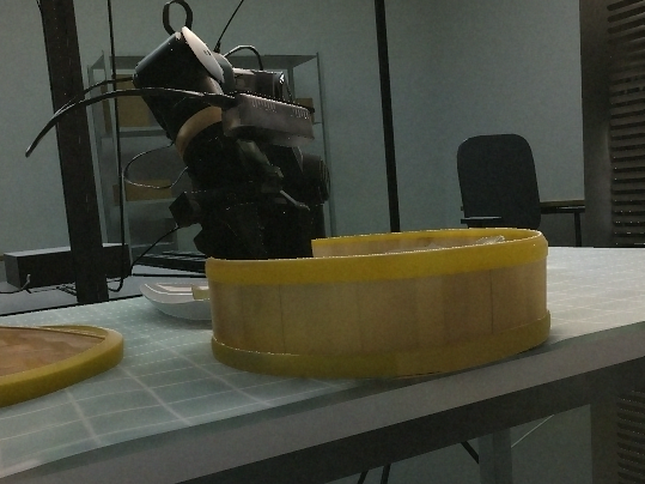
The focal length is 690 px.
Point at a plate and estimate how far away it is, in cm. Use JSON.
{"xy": [182, 306], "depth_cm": 67.7}
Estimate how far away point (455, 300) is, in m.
0.424
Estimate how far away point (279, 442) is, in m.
0.386
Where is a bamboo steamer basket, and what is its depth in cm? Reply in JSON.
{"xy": [493, 315], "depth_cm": 43.5}
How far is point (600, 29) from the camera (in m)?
1.080
